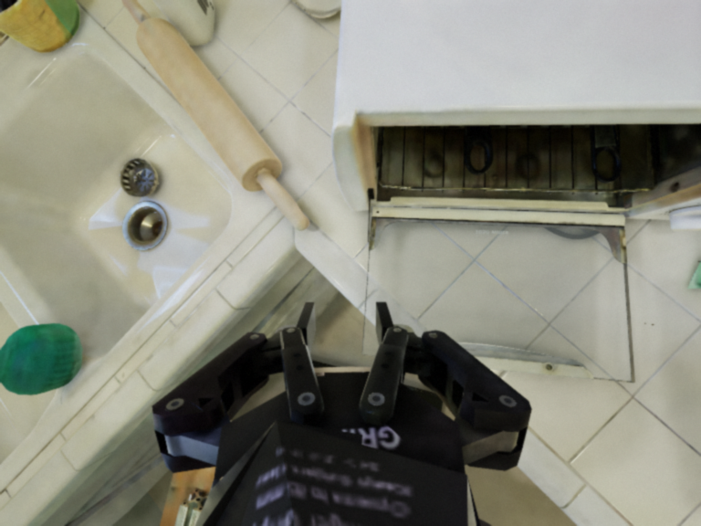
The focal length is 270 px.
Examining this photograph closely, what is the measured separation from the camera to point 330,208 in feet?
1.207

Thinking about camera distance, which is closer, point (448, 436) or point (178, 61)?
point (448, 436)

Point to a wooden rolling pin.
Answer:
(176, 56)

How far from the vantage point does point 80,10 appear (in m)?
0.454

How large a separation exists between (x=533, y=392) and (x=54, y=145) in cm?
88.2

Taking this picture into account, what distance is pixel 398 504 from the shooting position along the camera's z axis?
0.054 meters

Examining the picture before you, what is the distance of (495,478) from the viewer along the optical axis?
3.678 ft

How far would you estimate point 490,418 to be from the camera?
98mm

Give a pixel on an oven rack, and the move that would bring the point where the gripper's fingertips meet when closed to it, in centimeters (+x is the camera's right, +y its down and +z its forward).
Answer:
(430, 188), offset (8.6, -11.5, 8.2)

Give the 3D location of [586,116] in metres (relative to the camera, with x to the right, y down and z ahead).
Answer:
(0.130, -0.081, 0.151)

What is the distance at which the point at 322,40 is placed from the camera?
1.294 ft

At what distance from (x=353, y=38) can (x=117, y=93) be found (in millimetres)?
614

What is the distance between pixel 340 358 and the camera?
1.246m

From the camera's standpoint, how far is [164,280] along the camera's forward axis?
0.605 meters

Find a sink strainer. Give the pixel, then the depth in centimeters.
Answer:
(144, 184), 63.4 centimeters

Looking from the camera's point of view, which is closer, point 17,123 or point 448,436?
point 448,436

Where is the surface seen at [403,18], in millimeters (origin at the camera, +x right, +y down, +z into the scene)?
(32, -144, 162)

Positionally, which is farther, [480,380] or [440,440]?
[480,380]

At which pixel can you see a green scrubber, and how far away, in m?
(25, 350), 0.382 m

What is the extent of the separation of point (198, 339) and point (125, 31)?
50.4 cm

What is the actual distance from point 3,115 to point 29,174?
0.112 m
